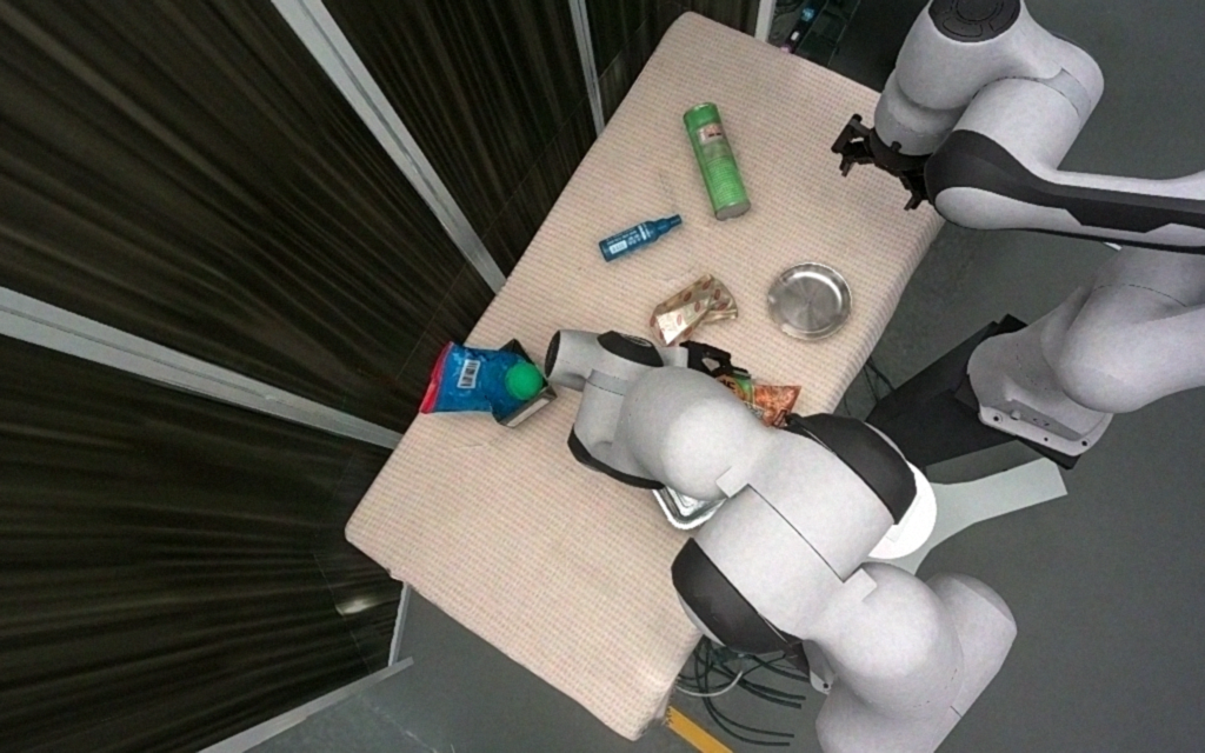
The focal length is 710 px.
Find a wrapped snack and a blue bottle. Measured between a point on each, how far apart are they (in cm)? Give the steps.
Wrapped snack: pixel (673, 326), depth ≈ 120.5 cm
Blue bottle: pixel (608, 246), depth ≈ 124.5 cm
Gap in the image plane ≈ 18.1 cm
Depth gap = 124.5 - 120.5 = 4.0 cm
Total distance = sqrt(gap in the image plane^2 + depth gap^2) = sqrt(18.1^2 + 4.0^2) = 18.5 cm
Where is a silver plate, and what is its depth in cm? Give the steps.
Pixel: (809, 304)
Opposite edges: (768, 301), (851, 301)
Size in the image = 851 - 768 = 83 px
Actual size ≈ 13.8 cm
Depth = focal length * actual size / size in the image = 710 * 13.8 / 83 = 118.0 cm
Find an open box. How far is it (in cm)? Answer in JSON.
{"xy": [545, 399], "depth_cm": 120.5}
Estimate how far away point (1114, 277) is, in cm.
81.8
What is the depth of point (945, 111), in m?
0.686
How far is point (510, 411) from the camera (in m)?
1.222
